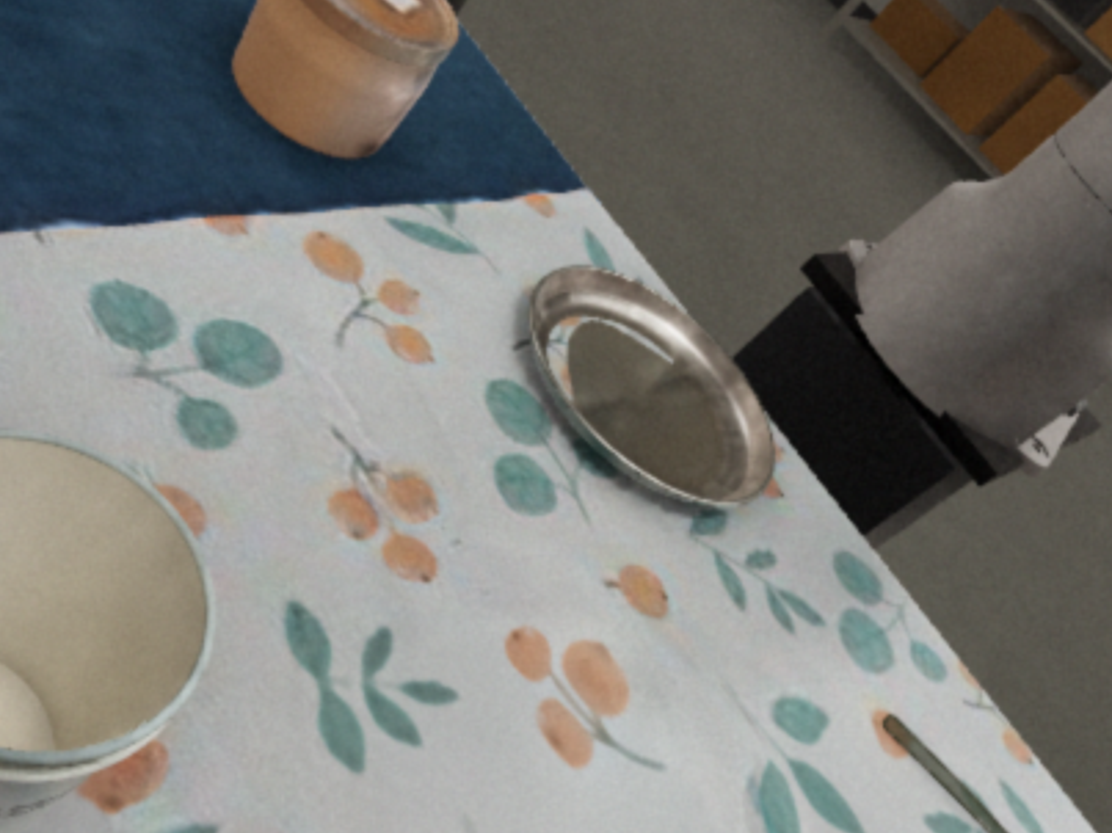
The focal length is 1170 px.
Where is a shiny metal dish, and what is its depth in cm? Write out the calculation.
Pixel: (666, 439)
Opposite edges: (541, 280), (758, 497)
Size in the image = sqrt((758 - 541)**2 + (497 - 280)**2) = 307 px
Real size ~ 13.8 cm
Depth = focal length * real size / size in the image = 1170 * 13.8 / 307 = 52.6 cm
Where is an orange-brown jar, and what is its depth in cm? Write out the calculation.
Pixel: (346, 86)
Opposite edges: (248, 24), (397, 124)
Size in the image = sqrt((397 - 248)**2 + (124 - 24)**2) = 179 px
Real size ~ 7.7 cm
Depth = focal length * real size / size in the image = 1170 * 7.7 / 179 = 50.3 cm
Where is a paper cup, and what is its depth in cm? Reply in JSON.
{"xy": [73, 575], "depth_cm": 26.7}
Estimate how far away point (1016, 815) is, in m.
0.495
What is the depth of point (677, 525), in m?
0.495
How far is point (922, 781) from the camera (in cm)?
47.5
